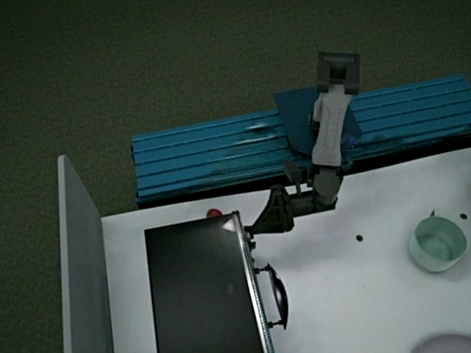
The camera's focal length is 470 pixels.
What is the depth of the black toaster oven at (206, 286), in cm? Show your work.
Real size ≈ 27.6 cm
Edges: (150, 292), (280, 279)
Apparent size = sqrt((280 - 150)^2 + (292 - 279)^2) = 131 px
Distance from the camera = focal length * real size / apparent size = 470 * 27.6 / 131 = 99.0 cm
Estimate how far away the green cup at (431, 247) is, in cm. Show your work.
Real size ≈ 14.2 cm
Edges: (416, 263), (456, 223)
Apparent size = sqrt((456 - 416)^2 + (263 - 223)^2) = 57 px
Distance from the camera = focal length * real size / apparent size = 470 * 14.2 / 57 = 117.1 cm
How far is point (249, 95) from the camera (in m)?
2.361
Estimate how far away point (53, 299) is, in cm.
180.0
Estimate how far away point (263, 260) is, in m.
1.237
